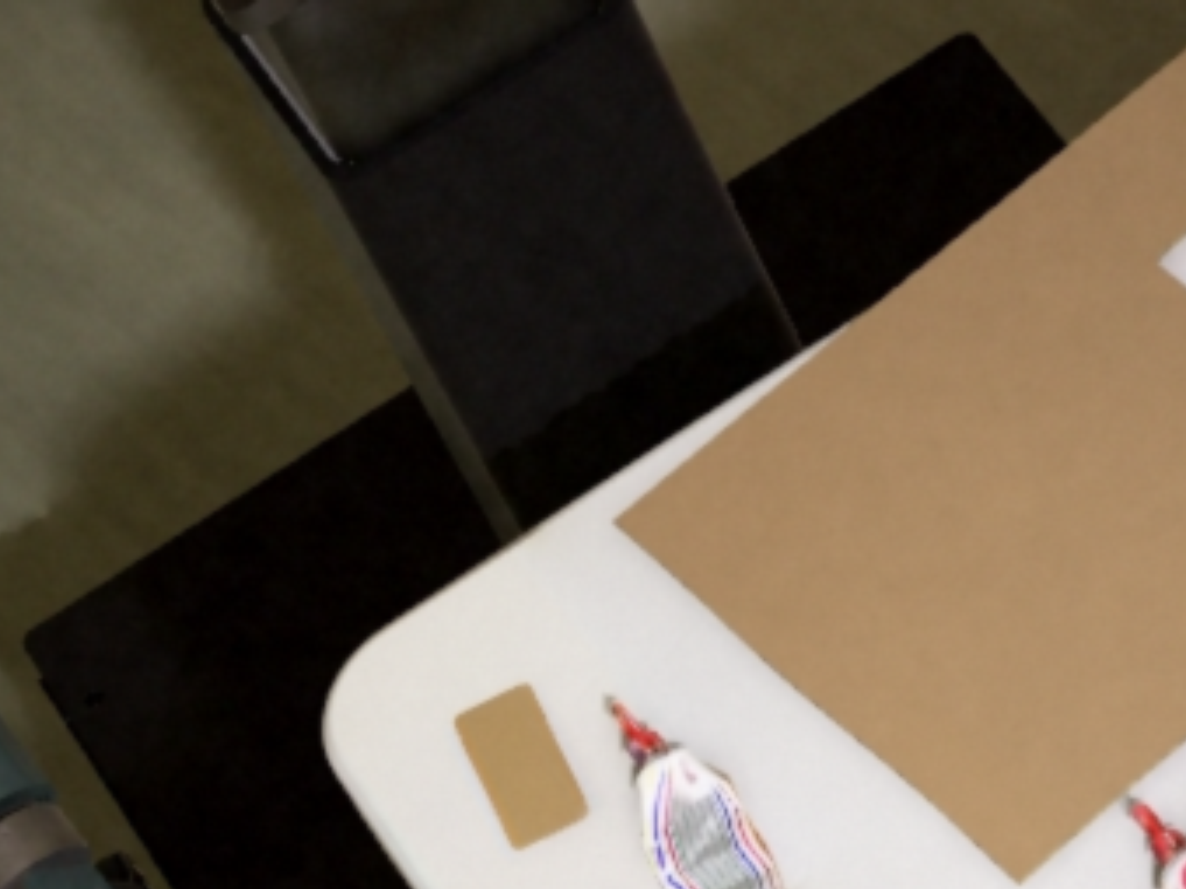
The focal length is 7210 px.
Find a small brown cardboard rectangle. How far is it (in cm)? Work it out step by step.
Pixel: (505, 743)
Edges: (482, 785), (559, 747)
Apparent size = √((559 − 482)² + (785 − 747)²) = 86 px
True size ≈ 3.2 cm
Depth = focal length × true size / apparent size = 7210 × 3.2 / 86 = 268.3 cm
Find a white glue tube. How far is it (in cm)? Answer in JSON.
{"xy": [722, 866], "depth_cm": 261.0}
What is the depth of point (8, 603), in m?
3.820
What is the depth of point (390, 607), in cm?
339.1
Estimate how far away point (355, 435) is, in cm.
345.7
